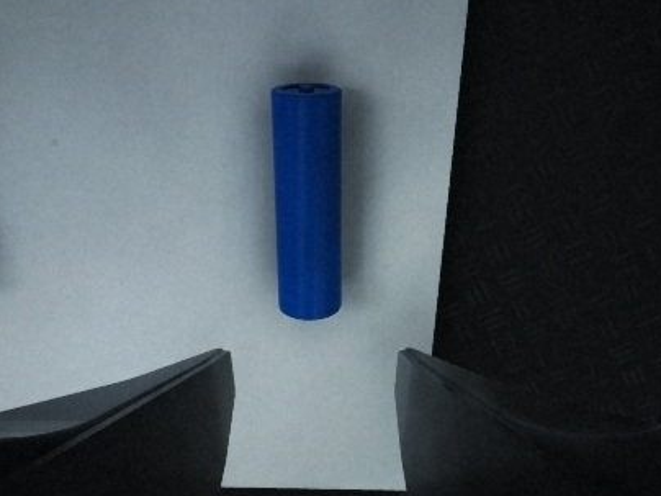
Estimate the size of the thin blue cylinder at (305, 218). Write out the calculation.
Physical size ≈ 5.0 cm
Edges: (305, 83), (305, 320)
Size in the image = 320 − 83 = 237 px
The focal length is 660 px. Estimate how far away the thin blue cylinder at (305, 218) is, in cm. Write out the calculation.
Depth = focal length × physical size / size in the image = 660 × 5.0 / 237 = 13.9 cm
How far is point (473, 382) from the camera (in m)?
0.076
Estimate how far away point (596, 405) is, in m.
0.177
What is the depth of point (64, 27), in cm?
13.5
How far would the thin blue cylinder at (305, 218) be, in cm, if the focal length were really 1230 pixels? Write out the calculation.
Depth = focal length × physical size / size in the image = 1230 × 5.0 / 237 = 25.9 cm
